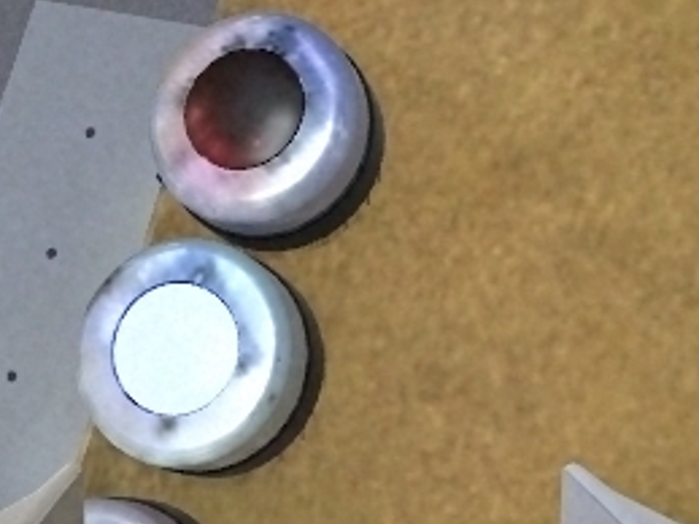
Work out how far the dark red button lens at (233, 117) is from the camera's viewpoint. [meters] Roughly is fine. 0.35
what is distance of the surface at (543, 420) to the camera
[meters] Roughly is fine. 0.35
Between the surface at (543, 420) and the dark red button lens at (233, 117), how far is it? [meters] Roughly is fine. 0.13
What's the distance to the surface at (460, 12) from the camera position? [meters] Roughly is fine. 0.39
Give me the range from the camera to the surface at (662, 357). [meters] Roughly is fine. 0.34
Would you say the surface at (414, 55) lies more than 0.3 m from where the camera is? Yes.
